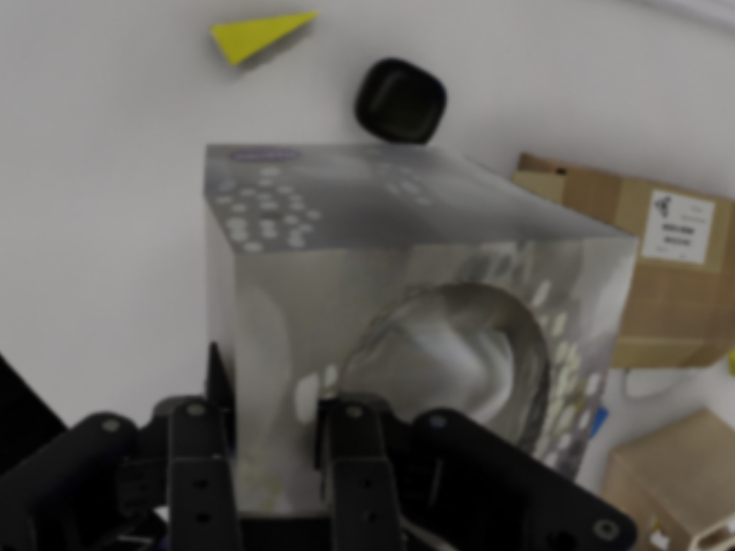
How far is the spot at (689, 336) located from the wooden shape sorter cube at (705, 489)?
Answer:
15.8 cm.
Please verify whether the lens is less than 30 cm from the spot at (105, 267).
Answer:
No.
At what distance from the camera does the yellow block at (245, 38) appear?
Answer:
32.9 cm.
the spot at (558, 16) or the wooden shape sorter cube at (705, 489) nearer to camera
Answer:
The spot at (558, 16).
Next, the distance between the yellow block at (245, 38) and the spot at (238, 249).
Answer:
23.6 cm.
